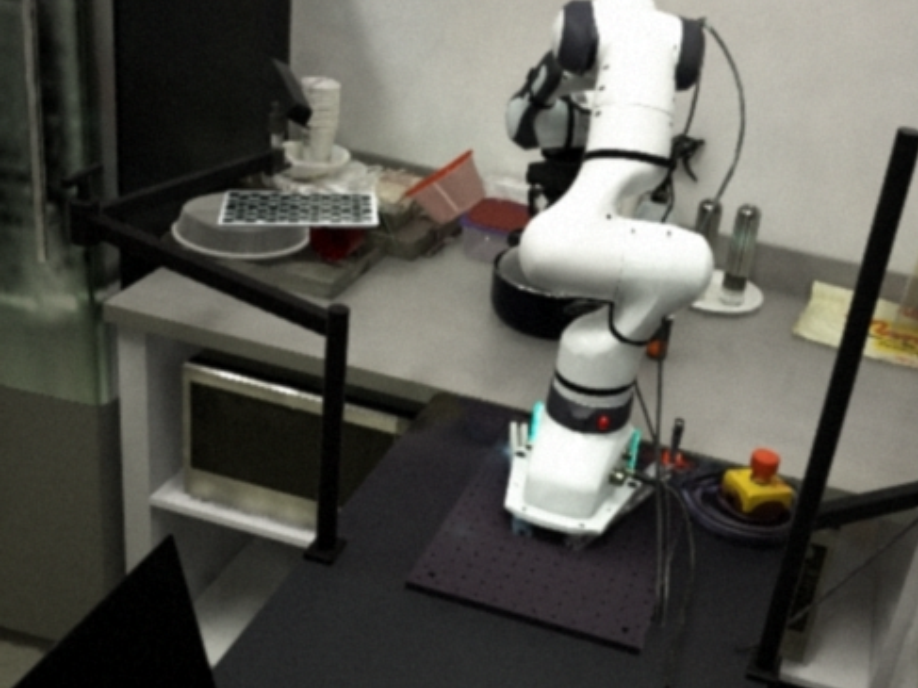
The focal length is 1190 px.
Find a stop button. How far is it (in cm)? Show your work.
Pixel: (751, 491)
Endpoints: (723, 487), (789, 487)
Size in the image = 789 - 723 = 66 px
Actual size ≈ 9.6 cm
Depth = focal length * actual size / size in the image = 1190 * 9.6 / 66 = 173.1 cm
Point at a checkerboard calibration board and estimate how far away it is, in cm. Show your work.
Pixel: (259, 208)
Endpoints: (222, 209), (376, 209)
Size in the image = 376 - 222 = 154 px
Actual size ≈ 29.9 cm
Depth = focal length * actual size / size in the image = 1190 * 29.9 / 154 = 231.0 cm
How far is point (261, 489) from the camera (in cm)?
228.7
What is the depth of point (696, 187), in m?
2.61
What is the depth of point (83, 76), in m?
2.01
